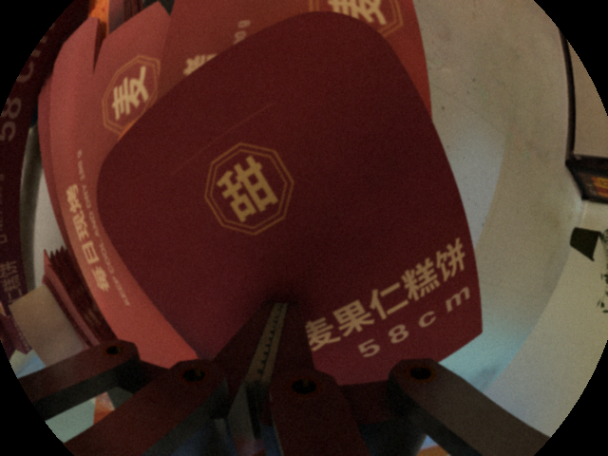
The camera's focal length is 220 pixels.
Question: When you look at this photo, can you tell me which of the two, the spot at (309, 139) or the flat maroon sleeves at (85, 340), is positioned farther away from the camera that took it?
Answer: flat maroon sleeves at (85, 340)

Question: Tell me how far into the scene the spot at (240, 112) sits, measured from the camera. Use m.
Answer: 0.072

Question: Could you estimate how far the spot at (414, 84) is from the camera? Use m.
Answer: 0.070

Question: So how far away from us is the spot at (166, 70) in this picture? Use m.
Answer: 0.067

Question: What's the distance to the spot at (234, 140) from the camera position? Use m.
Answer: 0.074

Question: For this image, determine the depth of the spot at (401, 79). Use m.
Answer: 0.068

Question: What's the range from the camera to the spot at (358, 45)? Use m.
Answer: 0.064

